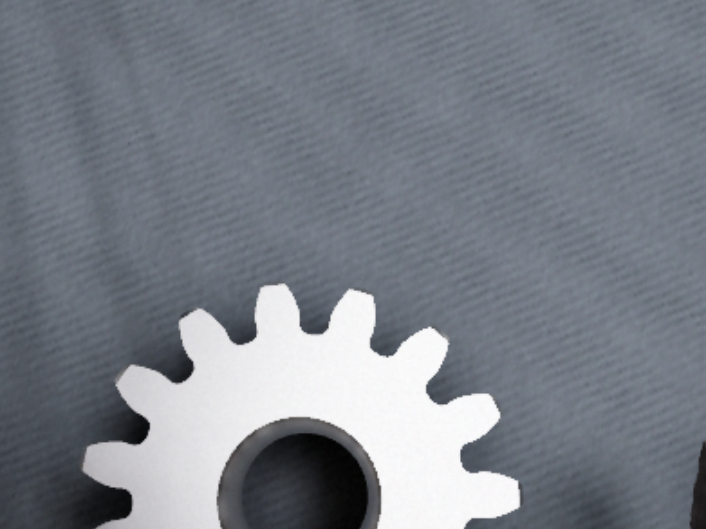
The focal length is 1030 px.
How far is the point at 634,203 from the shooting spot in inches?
5.14

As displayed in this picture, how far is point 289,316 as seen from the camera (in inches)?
3.95

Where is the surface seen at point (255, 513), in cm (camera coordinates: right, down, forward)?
(-1.2, 3.0, 12.1)

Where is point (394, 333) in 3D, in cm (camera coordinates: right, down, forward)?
(0.5, 0.8, 12.6)

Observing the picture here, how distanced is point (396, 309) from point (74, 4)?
0.058m

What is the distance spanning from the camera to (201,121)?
0.131 meters

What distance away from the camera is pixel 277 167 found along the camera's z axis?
0.130 m

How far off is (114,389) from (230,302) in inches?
0.69

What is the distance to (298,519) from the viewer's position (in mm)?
121

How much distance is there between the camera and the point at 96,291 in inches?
4.98

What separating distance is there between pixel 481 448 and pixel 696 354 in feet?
0.095

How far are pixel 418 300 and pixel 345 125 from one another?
24mm

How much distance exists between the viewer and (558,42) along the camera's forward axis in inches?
5.31

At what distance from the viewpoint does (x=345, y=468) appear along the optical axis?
0.123m

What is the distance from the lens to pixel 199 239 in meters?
0.128

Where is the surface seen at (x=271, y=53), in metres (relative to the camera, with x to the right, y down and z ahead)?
(-0.010, -0.027, 0.134)
